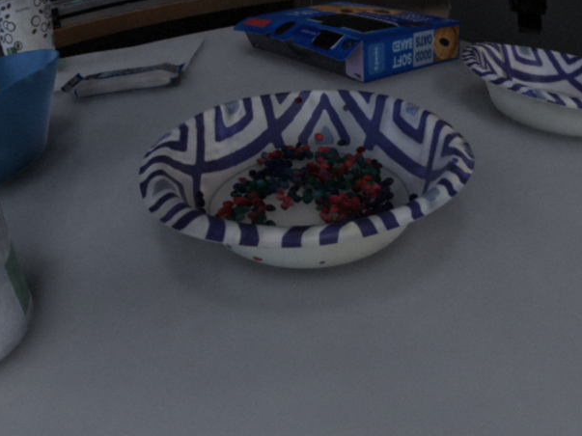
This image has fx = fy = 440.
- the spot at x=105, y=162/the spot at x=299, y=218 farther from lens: the spot at x=105, y=162
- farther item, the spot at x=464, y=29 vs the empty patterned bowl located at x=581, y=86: the spot at x=464, y=29
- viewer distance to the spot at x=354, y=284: 17.0 cm
